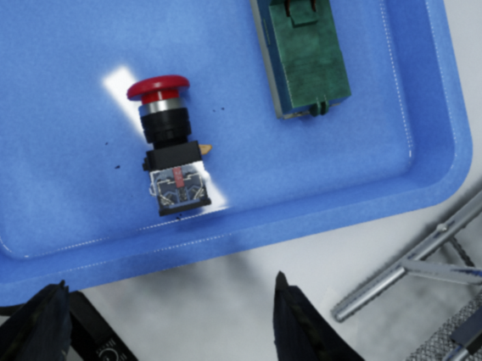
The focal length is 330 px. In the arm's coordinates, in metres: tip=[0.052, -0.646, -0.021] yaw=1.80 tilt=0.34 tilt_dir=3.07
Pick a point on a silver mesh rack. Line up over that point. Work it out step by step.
Silver mesh rack: pixel (475, 329)
Spot straight below the gripper: (174, 245)
Offset right in the picture ≈ 0.144 m
Offset up in the picture ≈ -0.035 m
Picture right, in the arm's axes = (cos(yaw), sin(yaw)) = (cos(1.80), sin(1.80)) = (-0.227, 0.974)
Picture up, in the arm's axes = (-sin(yaw), cos(yaw)) = (-0.974, -0.227)
Move = offset right × picture right + offset up × picture up = 0.144 × (-0.227, 0.974) + (-0.035) × (-0.974, -0.227) = (0.001, 0.148) m
Goal = tip + move = (0.052, -0.646) + (0.001, 0.148) = (0.053, -0.498) m
Distance to move = √(0.001² + 0.148²) = 0.148 m
Lined up already (within 0.02 m)? 0.148 ≥ 0.02, so no
